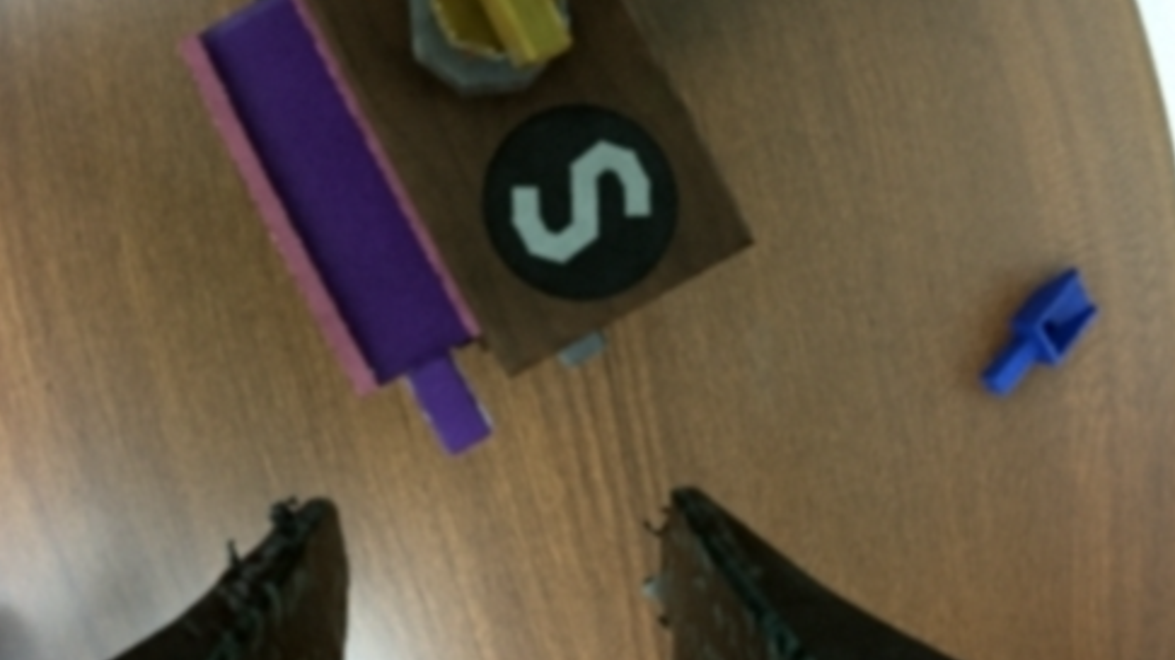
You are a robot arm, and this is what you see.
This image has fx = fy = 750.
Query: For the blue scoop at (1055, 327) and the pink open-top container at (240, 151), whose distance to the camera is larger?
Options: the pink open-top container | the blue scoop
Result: the blue scoop
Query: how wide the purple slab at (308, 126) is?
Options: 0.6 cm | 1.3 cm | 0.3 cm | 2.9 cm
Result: 2.9 cm
